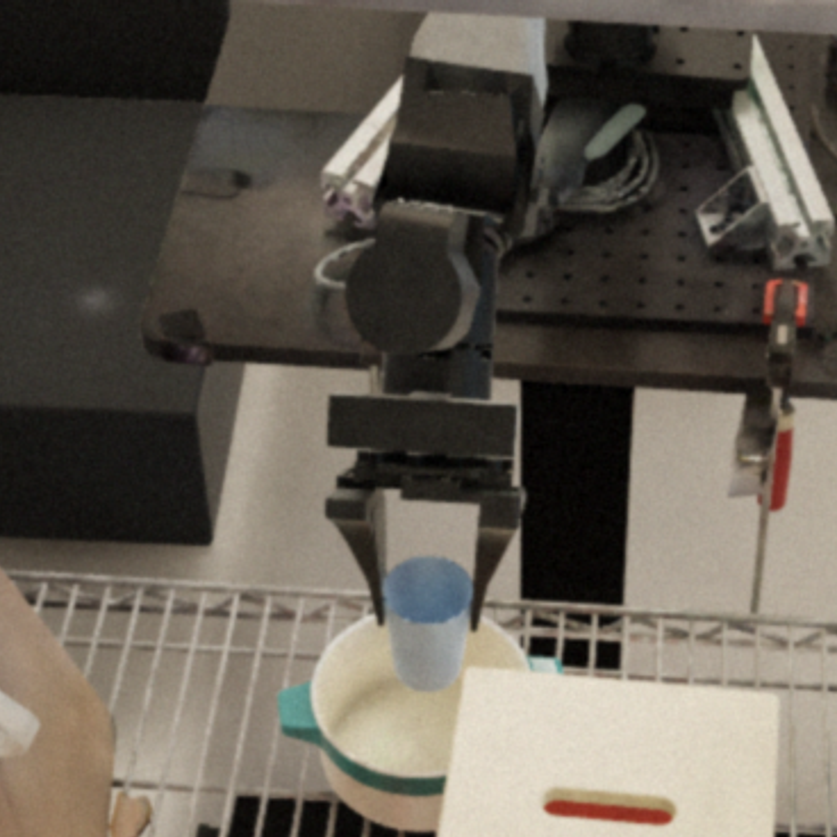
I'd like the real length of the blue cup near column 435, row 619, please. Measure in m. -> 0.08 metres
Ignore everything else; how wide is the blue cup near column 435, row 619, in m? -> 0.04 metres
